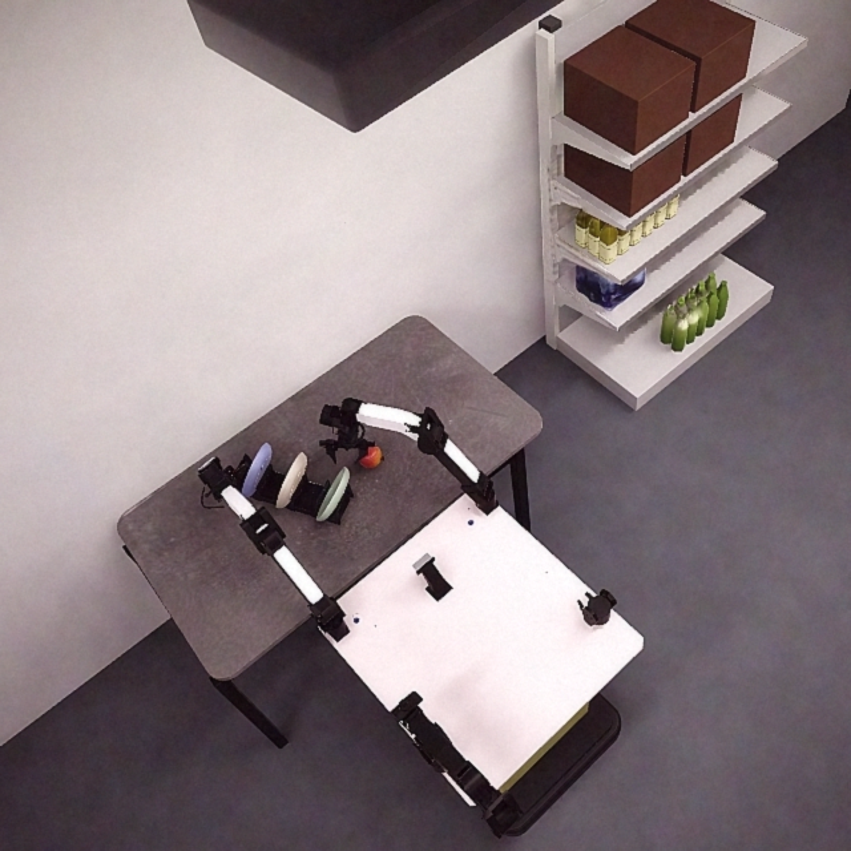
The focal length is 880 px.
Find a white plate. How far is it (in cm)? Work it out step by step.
Location: (293, 482)
Opposite edges: (278, 507), (305, 454)
Apparent span = sqrt((305 - 278)**2 + (507 - 454)**2) = 59 px
True span ~ 18.8 cm
Distance from the camera = focal length * true span / apparent span = 880 * 18.8 / 59 = 280.4 cm
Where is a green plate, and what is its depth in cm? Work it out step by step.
Location: (330, 505)
Opposite edges: (321, 521), (347, 469)
Apparent span = sqrt((347 - 321)**2 + (521 - 469)**2) = 58 px
True span ~ 18.0 cm
Distance from the camera = focal length * true span / apparent span = 880 * 18.0 / 58 = 273.1 cm
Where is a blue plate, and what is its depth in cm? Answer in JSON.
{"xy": [262, 462], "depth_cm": 284.2}
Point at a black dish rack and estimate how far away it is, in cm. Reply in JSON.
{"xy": [313, 497], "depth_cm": 292.5}
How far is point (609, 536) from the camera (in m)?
3.531
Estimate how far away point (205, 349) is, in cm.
280.7
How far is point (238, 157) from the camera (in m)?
2.446
